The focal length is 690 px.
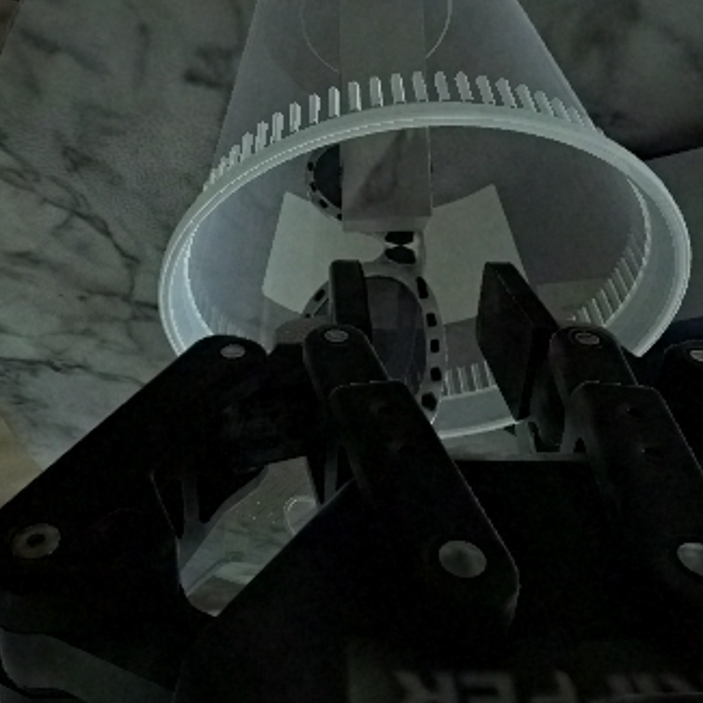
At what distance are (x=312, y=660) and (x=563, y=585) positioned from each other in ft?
0.10

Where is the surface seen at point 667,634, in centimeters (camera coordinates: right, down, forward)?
(3.2, 2.9, 7.6)

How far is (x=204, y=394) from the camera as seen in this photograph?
0.11m

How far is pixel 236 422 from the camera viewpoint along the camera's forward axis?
11.8 cm

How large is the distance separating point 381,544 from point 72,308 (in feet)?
1.10

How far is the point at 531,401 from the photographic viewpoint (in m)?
0.14

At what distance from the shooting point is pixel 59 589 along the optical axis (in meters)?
0.07

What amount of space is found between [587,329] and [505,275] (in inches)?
1.24

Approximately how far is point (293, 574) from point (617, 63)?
0.835 feet

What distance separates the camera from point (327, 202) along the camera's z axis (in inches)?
8.68

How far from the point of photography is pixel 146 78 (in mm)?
257

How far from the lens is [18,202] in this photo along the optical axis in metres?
0.31

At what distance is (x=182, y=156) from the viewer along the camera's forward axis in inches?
11.40

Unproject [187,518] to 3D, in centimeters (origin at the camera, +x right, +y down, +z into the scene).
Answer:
(-2.6, 2.5, 10.6)

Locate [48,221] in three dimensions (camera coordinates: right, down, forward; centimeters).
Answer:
(-14.7, -6.3, 31.7)

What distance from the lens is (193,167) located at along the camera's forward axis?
295 mm
